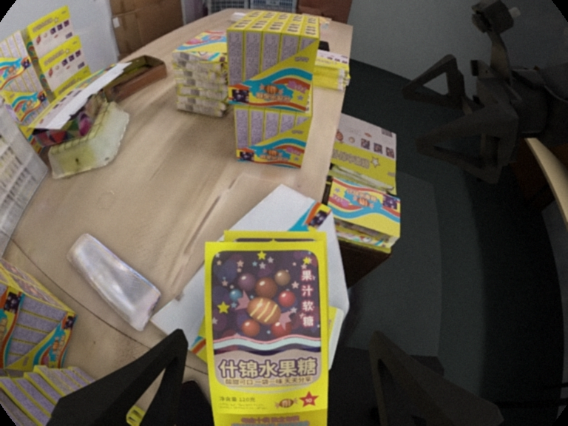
### distance from camera to the candy box at (242, 316) (cm)? Tell me briefly.
The camera is separated from the candy box at (242, 316) by 17.0 cm.

### distance from camera to the surface at (419, 304) (cm)? Tell me briefly.
The camera is separated from the surface at (419, 304) by 110.0 cm.

### distance from camera to the surface at (291, 313) (cm)? Tell me briefly.
The camera is separated from the surface at (291, 313) by 17.4 cm.

### distance from camera to the surface at (233, 87) (cm)? Tell me briefly.
The camera is separated from the surface at (233, 87) by 38.6 cm.

### distance from camera to the surface at (115, 299) (cm)? Tell me briefly.
The camera is separated from the surface at (115, 299) by 32.7 cm.

